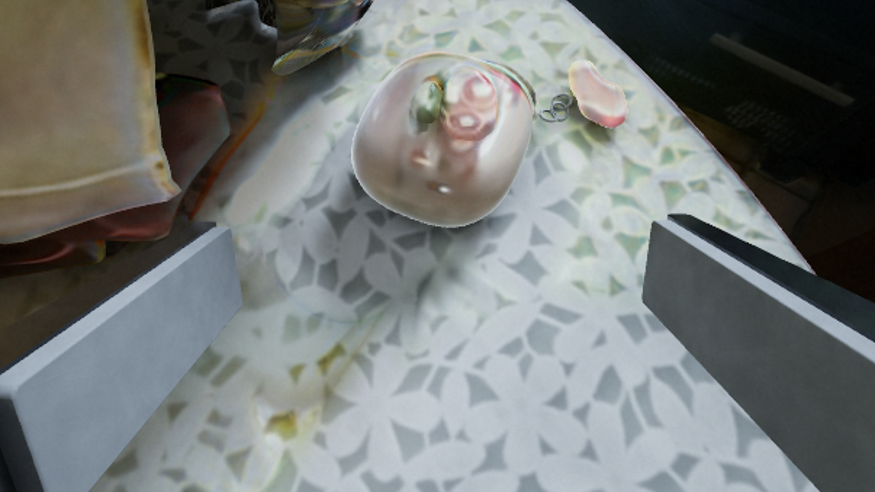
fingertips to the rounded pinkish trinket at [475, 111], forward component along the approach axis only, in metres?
0.045

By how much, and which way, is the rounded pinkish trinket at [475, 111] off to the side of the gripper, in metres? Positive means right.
0.011

